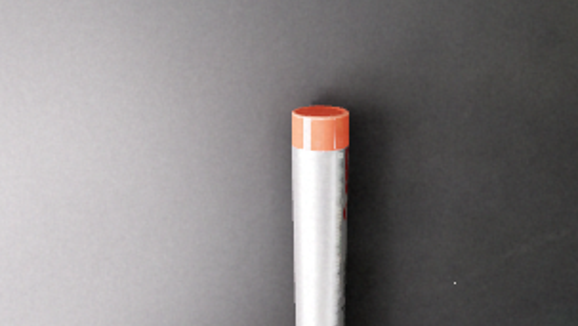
The spot at pixel (42, 201) and the marker pen at pixel (317, 197) sit about 9 centimeters from each other.
The spot at pixel (550, 231) and the spot at pixel (147, 157) sit about 13 centimeters from each other.
The spot at pixel (134, 279) and the spot at pixel (451, 222) sit about 11 centimeters from each other.
The spot at pixel (0, 269) and the spot at pixel (336, 149) sit about 13 centimeters from each other.
The depth of the marker pen at pixel (317, 197) is 13 centimeters.
